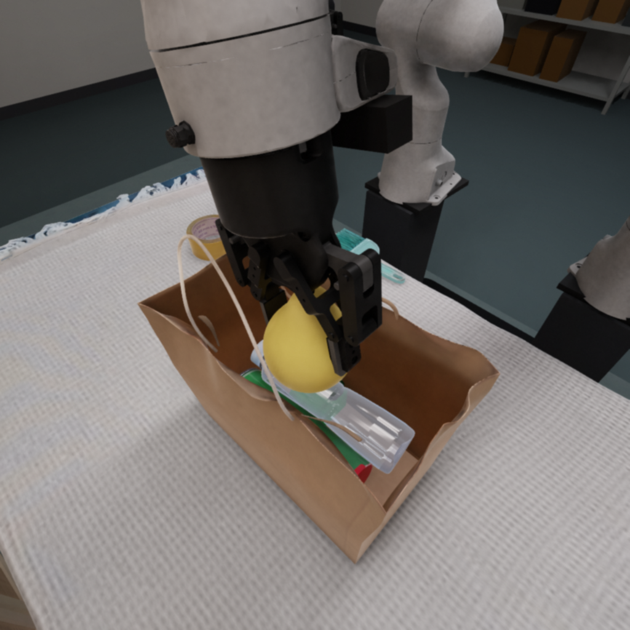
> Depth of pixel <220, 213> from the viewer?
236 mm.
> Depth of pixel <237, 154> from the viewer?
192 mm.
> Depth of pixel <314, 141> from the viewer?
210 mm.
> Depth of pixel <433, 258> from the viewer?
1979 mm.
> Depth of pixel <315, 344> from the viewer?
287 mm.
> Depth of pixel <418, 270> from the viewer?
1166 mm.
